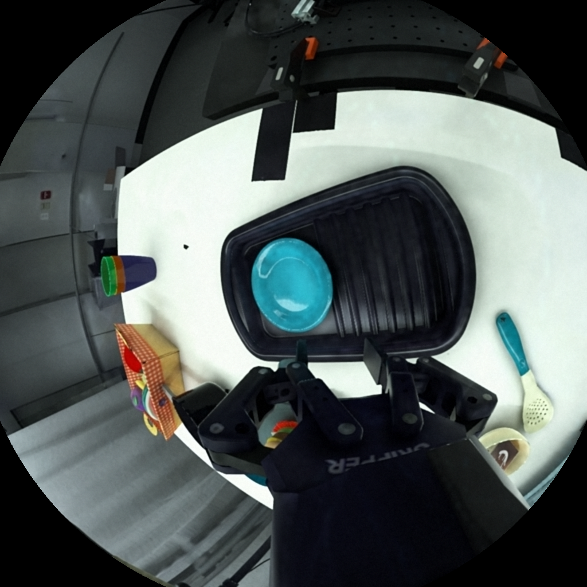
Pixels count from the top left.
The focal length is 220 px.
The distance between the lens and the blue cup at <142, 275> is 0.368 m.
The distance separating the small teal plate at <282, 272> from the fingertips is 0.105 m.
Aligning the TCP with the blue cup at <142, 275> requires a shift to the left.
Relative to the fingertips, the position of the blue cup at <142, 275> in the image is higher.
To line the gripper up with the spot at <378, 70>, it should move 0.054 m right and 0.275 m up.
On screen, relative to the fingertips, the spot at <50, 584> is lower.
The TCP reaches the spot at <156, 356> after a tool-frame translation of 0.298 m left, 0.115 m down and 0.165 m forward.
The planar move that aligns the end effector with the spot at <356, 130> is 0.028 m right and 0.196 m up.
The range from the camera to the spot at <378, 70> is 0.131 m.
